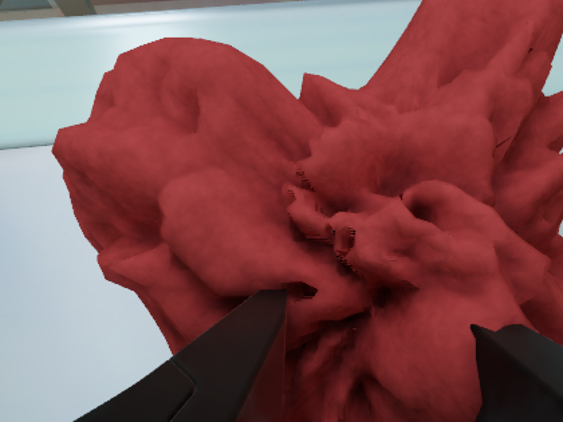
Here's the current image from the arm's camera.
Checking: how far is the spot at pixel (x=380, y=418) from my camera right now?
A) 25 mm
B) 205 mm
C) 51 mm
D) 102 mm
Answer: D)
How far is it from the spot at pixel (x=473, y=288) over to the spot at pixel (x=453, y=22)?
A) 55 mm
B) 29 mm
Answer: A)
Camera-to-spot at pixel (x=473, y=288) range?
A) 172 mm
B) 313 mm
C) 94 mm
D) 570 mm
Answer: C)
